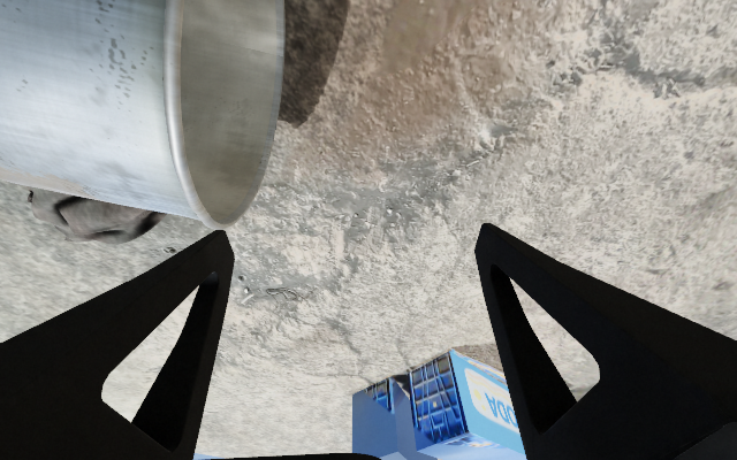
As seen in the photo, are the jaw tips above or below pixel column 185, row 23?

Below

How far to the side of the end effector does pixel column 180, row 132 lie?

Left by 95 millimeters

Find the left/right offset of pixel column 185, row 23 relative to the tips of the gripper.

Left by 181 millimeters

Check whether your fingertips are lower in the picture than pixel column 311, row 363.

No

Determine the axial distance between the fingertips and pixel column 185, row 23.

337 millimeters

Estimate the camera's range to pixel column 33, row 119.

180 millimeters

